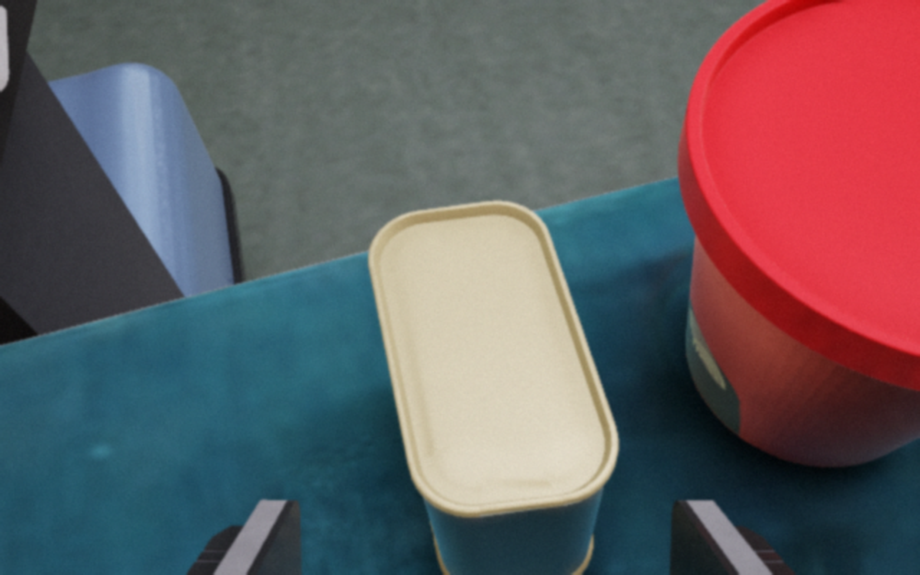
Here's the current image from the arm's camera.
What's the gripper-frame vertical offset between the gripper's line and point [628, 269]?
A) down: 3.7 centimetres B) up: 3.7 centimetres
=> B
In a straight line, how far is point [25, 141] from the fingertips?
A) 24.7 centimetres B) 56.0 centimetres C) 37.2 centimetres D) 84.3 centimetres
=> C
How far away is point [873, 450] from the hand's fingertips?
A) 15.1 centimetres B) 30.2 centimetres C) 60.4 centimetres D) 7.5 centimetres
=> A
